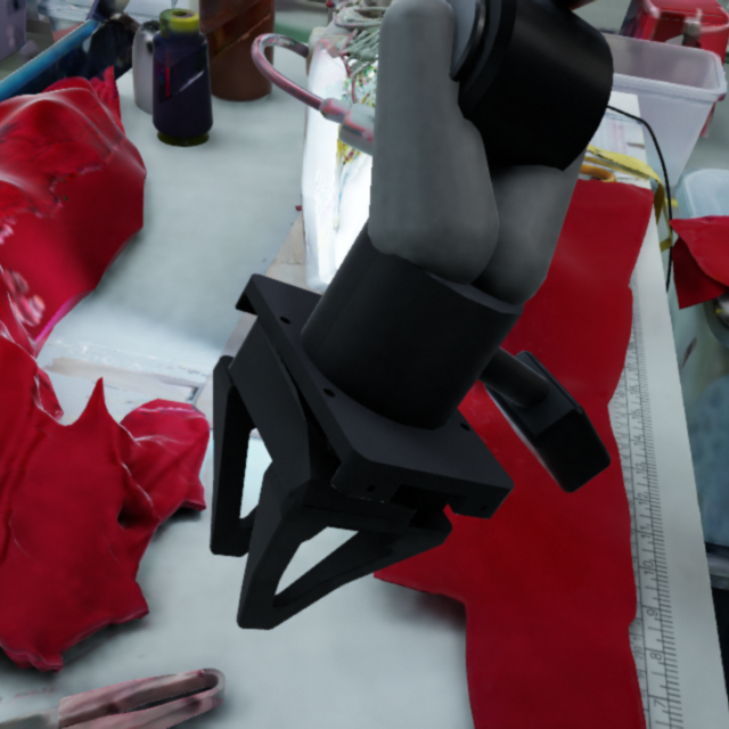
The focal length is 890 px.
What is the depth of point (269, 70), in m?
0.425
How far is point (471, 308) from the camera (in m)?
0.258
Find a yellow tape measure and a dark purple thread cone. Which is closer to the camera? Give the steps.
Yellow tape measure: at (657, 198), depth ≈ 86.9 cm
Dark purple thread cone: at (187, 79), depth ≈ 78.1 cm
Depths: 78.1 < 86.9
Answer: dark purple thread cone
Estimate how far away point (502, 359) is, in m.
0.309
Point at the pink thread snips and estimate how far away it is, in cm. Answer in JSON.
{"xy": [88, 706], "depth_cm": 36.3}
